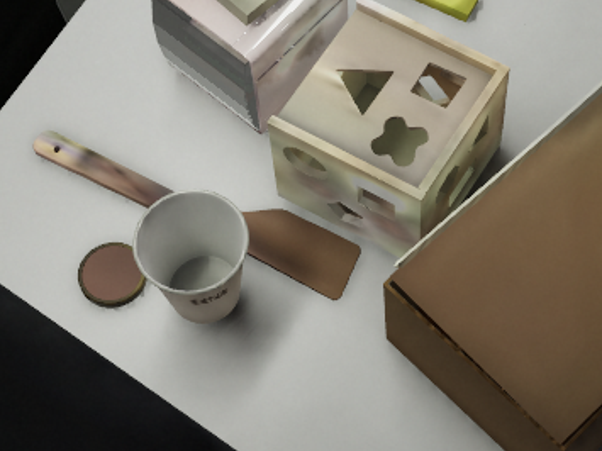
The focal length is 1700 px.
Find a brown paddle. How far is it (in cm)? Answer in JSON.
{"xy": [294, 234], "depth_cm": 146.3}
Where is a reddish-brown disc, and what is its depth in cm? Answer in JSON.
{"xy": [107, 285], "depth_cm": 142.6}
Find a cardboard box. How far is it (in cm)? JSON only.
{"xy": [558, 317], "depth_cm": 130.6}
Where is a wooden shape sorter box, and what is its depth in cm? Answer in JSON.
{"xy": [373, 209], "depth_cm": 140.6}
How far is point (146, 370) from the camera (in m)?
1.403
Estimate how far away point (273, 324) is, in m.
1.429
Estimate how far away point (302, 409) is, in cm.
139.7
